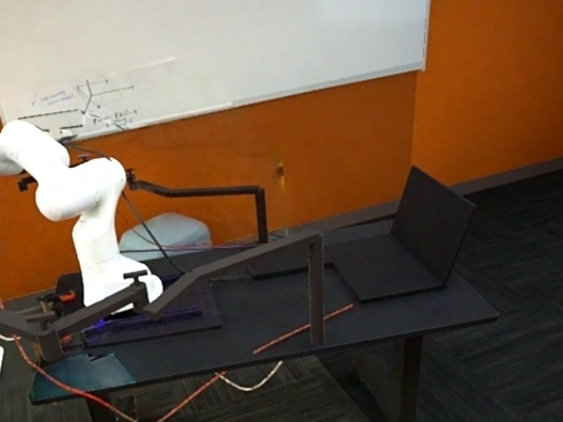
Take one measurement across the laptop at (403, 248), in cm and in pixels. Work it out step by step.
Physical size ~ 38.7 cm
Edge pixels: (353, 294), (462, 196)
Size in the image = sqrt((462 - 353)**2 + (294 - 196)**2) = 147 px
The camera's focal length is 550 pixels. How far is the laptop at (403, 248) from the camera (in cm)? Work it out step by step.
Distance from the camera = focal length * physical size / size in the image = 550 * 38.7 / 147 = 144.8 cm
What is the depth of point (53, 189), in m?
1.31
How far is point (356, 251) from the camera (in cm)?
171.6
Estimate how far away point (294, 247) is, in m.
1.20
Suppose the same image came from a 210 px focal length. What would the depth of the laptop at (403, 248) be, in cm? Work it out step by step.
Distance from the camera = focal length * physical size / size in the image = 210 * 38.7 / 147 = 55.3 cm
